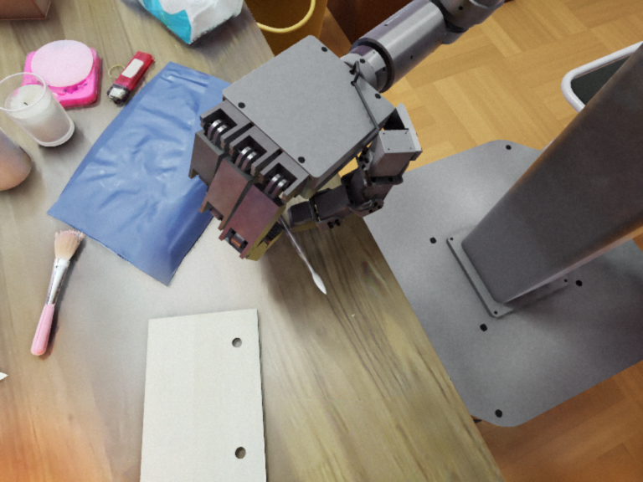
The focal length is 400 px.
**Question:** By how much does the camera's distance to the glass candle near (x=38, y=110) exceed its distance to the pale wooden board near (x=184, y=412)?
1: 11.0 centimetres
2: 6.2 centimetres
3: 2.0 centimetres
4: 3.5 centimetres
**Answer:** 2

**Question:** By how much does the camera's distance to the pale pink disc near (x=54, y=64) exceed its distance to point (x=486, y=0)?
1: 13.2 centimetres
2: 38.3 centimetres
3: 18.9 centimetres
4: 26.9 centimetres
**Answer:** 1

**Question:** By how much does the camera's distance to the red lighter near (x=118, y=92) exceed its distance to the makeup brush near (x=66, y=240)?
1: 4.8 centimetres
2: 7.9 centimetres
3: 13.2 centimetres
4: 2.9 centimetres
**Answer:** 2

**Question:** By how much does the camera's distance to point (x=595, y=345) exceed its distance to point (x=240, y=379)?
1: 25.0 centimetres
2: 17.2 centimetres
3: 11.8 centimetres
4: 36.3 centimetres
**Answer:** 4

